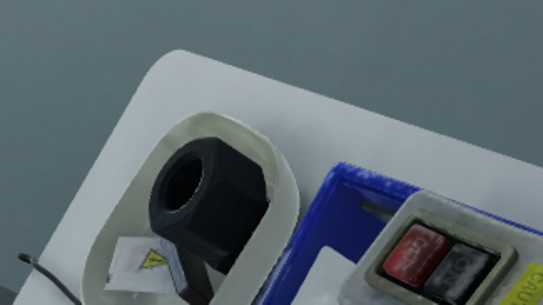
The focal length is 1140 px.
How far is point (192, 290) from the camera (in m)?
0.62
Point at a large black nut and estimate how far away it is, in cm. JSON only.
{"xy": [223, 199], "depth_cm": 58.5}
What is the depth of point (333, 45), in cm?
201.0
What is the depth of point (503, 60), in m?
1.70
